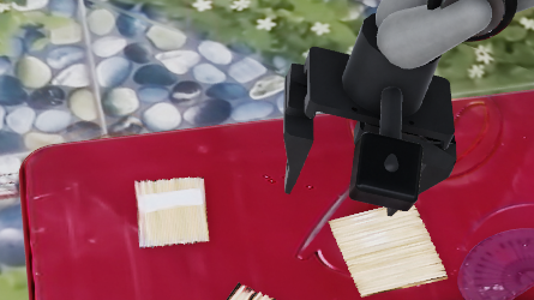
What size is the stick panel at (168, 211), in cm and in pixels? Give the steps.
True size ≈ 5.2 cm
Edges: (136, 214), (206, 209)
Apparent size = √((206 − 136)² + (214 − 209)²) = 70 px
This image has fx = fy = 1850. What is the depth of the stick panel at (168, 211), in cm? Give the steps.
Distance from the camera = focal length × true size / apparent size = 1850 × 5.2 / 70 = 137.4 cm
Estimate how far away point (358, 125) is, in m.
1.25
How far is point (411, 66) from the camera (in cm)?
121.1
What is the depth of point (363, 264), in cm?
135.1
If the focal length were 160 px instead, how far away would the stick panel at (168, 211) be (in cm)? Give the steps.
Distance from the camera = focal length × true size / apparent size = 160 × 5.2 / 70 = 11.9 cm
